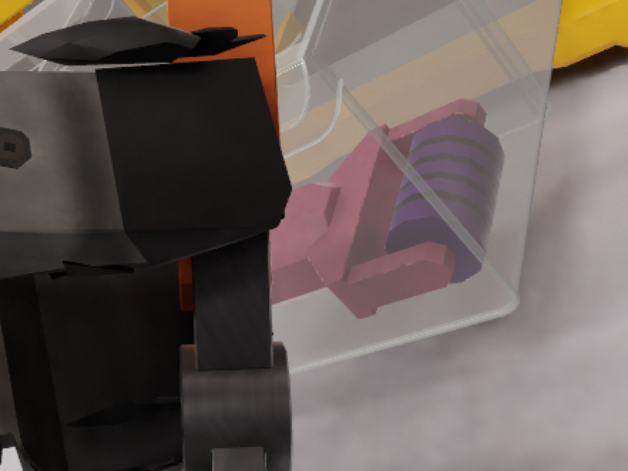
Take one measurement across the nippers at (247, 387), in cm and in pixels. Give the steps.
Real size ≈ 1.4 cm
Opposite edges: (181, 389), (290, 386)
Size in the image = √((290 − 181)² + (389 − 386)²) = 109 px
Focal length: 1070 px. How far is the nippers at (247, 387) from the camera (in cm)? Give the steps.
Depth = focal length × real size / size in the image = 1070 × 1.4 / 109 = 13.7 cm
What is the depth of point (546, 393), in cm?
24.6
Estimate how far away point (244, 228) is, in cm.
12.5
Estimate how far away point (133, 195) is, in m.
0.121
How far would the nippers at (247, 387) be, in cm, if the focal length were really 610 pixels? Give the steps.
Depth = focal length × real size / size in the image = 610 × 1.4 / 109 = 7.8 cm
